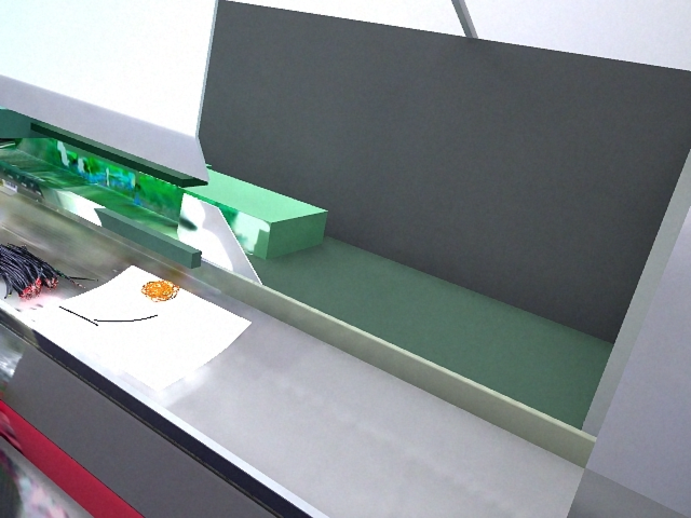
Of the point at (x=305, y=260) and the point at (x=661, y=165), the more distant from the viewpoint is the point at (x=305, y=260).
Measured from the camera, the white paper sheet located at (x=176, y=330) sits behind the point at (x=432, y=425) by 15 centimeters.
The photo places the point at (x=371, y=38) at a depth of 119 centimeters.
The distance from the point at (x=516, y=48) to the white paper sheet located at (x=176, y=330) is 79 centimeters.
